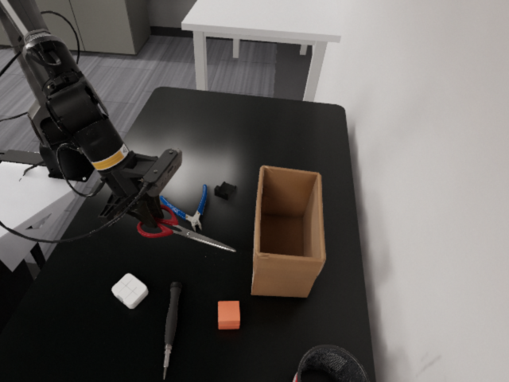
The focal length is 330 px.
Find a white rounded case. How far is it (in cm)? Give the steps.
Location: (128, 296)
Edge pixels: (119, 280), (141, 301)
Size in the image = sqrt((141 - 119)^2 + (301 - 280)^2) = 30 px
Real size ≈ 5.5 cm
Depth = focal length * real size / size in the image = 330 * 5.5 / 30 = 60.5 cm
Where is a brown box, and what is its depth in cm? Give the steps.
Location: (289, 245)
Edge pixels: (287, 296), (293, 169)
Size in the image = sqrt((293 - 287)^2 + (296 - 169)^2) = 127 px
Real size ≈ 22.9 cm
Depth = focal length * real size / size in the image = 330 * 22.9 / 127 = 59.5 cm
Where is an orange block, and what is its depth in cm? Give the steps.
Location: (227, 319)
Edge pixels: (229, 300), (229, 329)
Size in the image = 329 - 300 = 29 px
Real size ≈ 4.6 cm
Depth = focal length * real size / size in the image = 330 * 4.6 / 29 = 52.3 cm
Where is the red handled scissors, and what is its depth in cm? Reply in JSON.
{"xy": [165, 233], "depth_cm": 55.8}
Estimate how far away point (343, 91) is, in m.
1.20
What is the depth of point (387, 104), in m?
0.71
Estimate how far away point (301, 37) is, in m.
1.40
